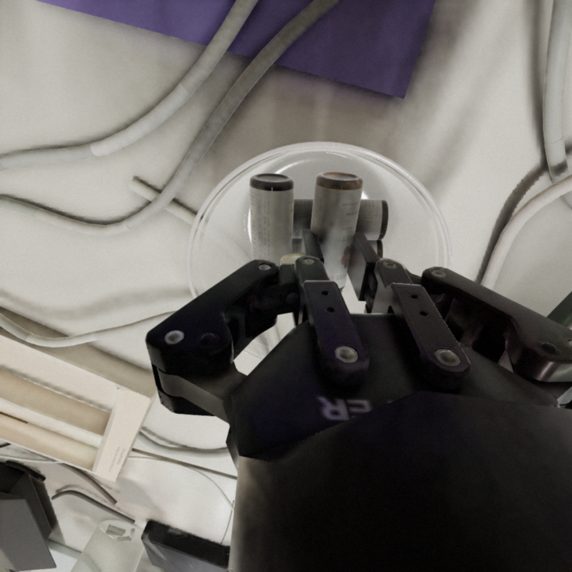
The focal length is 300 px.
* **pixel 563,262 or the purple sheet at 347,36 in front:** the purple sheet at 347,36
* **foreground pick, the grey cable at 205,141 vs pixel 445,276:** pixel 445,276
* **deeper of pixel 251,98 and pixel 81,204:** pixel 81,204
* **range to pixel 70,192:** 21.0 cm
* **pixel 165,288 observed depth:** 24.3 cm
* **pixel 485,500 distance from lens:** 3.2 cm
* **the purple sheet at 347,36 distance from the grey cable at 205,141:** 8.5 cm
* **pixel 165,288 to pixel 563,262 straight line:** 28.2 cm
